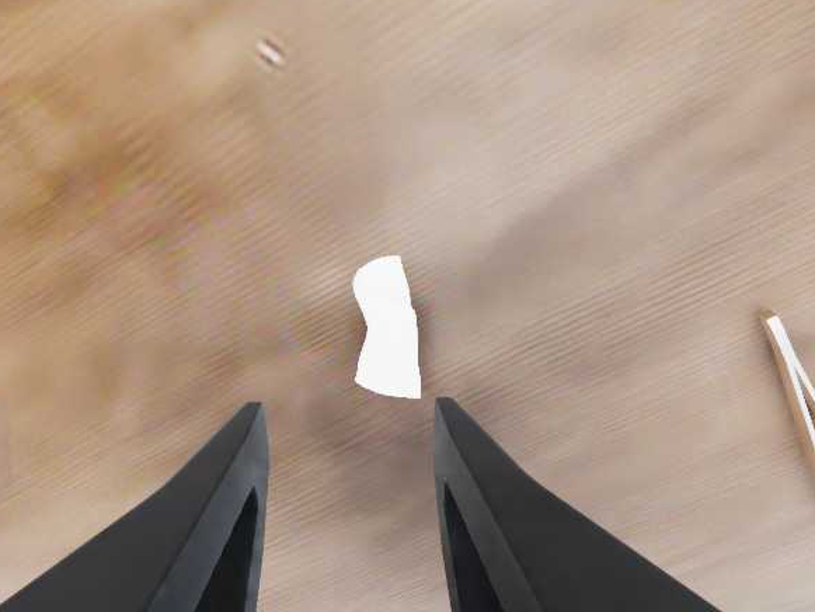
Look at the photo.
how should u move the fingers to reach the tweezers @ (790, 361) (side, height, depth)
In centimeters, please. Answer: Right by 8.9 centimeters, up by 0.3 centimeters, forward by 1.3 centimeters
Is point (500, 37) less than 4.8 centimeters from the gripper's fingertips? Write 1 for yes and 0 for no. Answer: 0
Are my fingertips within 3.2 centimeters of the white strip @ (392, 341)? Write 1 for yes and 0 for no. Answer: 1
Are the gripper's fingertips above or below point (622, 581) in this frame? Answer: Above
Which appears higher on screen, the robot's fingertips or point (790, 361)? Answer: Point (790, 361)
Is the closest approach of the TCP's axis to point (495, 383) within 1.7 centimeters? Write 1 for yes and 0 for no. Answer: 0
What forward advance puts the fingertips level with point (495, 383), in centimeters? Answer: 2.0 centimeters
